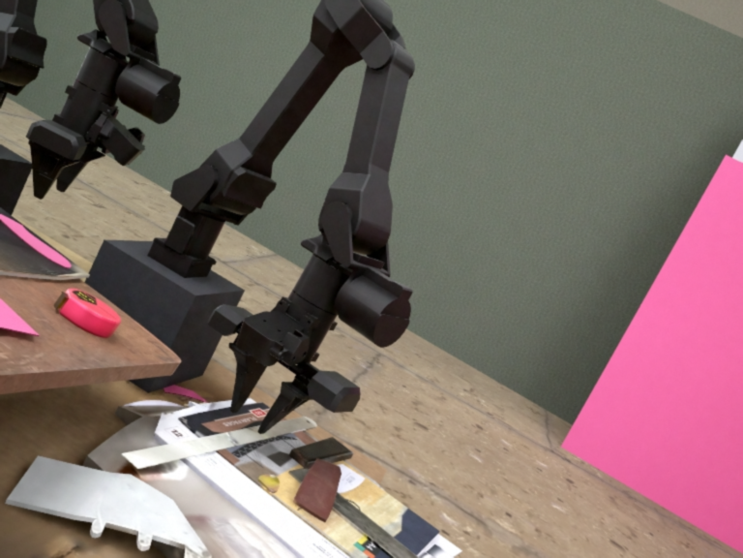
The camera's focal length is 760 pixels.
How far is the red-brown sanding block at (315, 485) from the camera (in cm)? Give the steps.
Real span: about 3.9 cm
Endpoints: (302, 479), (335, 496)
Span in the image = sqrt((335 - 302)^2 + (496 - 479)^2) = 37 px
Depth = focal length * real span / span in the image = 760 * 3.9 / 37 = 80.1 cm
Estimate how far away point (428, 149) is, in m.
2.181
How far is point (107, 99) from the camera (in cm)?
99.5
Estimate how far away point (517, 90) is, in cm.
211.2
